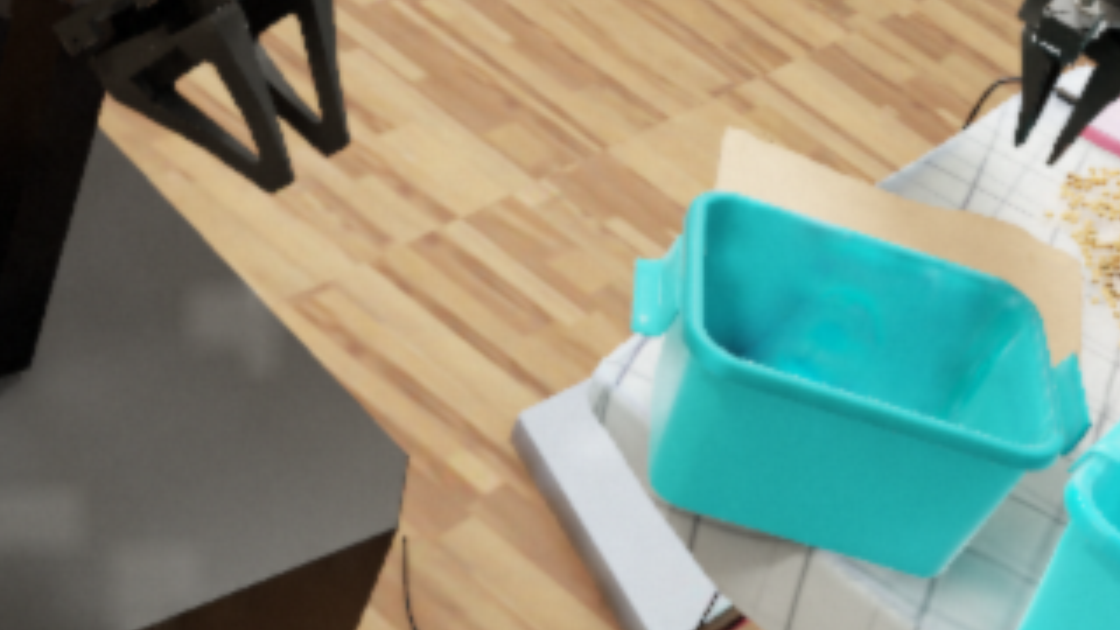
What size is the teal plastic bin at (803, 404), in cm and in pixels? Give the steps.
Actual span: about 20.9 cm
Edges: (630, 325), (1056, 459)
Span in the image = sqrt((1056 - 630)^2 + (459 - 325)^2) = 447 px
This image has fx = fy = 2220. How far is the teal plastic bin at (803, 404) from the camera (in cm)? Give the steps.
Distance = focal length * actual span / span in the image = 2220 * 20.9 / 447 = 103.8 cm
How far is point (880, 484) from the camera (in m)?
1.053
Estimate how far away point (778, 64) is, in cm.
312.6
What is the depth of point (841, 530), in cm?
107.4
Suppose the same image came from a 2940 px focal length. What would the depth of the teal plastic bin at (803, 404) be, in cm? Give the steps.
Distance = focal length * actual span / span in the image = 2940 * 20.9 / 447 = 137.5 cm
